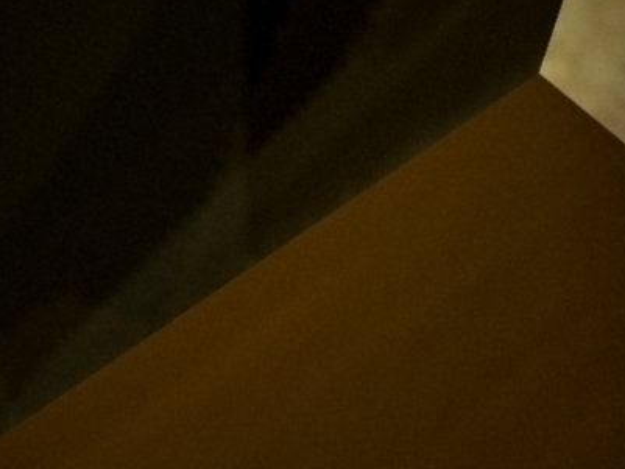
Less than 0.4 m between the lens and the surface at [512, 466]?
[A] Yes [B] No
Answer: [B]
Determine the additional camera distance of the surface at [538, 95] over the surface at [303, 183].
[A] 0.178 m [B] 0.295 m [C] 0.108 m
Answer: [C]
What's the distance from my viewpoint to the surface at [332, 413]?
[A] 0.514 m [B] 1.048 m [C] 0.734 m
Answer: [A]
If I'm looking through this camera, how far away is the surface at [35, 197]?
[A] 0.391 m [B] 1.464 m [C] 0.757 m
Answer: [A]
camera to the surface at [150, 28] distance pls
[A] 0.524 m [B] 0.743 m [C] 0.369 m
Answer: [C]
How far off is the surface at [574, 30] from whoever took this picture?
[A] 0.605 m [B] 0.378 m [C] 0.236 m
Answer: [A]
